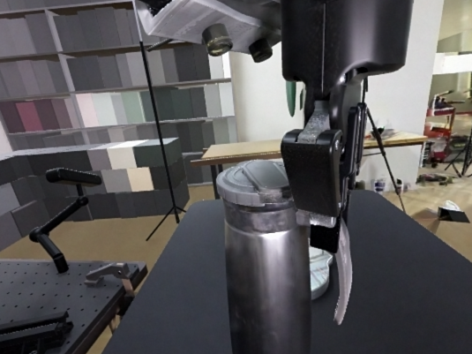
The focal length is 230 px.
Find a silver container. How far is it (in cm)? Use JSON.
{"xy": [260, 242], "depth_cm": 18.9}
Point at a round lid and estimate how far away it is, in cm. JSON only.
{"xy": [258, 179], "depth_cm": 18.6}
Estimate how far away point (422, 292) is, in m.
0.410
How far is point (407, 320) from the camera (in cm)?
36.4
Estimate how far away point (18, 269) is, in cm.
58.0
